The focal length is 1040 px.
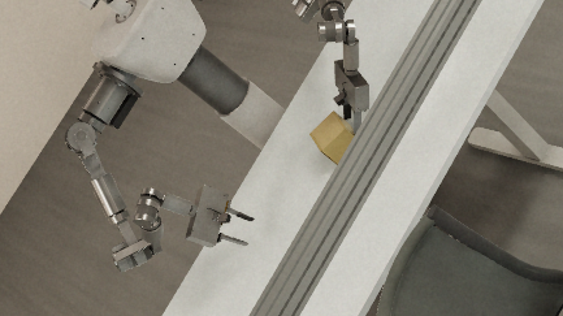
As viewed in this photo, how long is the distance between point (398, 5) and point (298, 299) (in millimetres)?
2123

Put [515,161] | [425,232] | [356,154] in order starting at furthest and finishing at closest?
[515,161], [425,232], [356,154]

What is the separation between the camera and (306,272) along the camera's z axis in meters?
1.328

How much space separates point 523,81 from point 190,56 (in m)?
1.356

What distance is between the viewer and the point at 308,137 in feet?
10.736

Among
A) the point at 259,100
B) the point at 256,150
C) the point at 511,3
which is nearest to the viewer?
the point at 511,3

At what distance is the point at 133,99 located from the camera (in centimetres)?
320.7

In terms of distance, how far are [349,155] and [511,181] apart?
2.419m

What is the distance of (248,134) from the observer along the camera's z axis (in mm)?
3503

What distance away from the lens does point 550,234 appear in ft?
11.333

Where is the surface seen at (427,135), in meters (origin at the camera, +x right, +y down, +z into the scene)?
(0.409, -0.062, 2.928)

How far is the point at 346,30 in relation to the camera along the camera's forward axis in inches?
114.45

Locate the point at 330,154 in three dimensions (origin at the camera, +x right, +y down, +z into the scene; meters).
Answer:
(0.146, -0.012, 3.082)

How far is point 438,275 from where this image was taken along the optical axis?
2423 mm

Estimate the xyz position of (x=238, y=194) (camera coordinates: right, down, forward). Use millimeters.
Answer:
(-138, 117, 3358)

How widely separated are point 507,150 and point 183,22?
1.281 meters

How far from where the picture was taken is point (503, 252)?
2.473 meters

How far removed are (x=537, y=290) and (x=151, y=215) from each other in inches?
42.89

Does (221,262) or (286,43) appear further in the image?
(286,43)

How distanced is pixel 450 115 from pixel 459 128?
2.53 inches

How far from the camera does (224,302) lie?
3133 millimetres

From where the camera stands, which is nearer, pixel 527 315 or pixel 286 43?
pixel 527 315
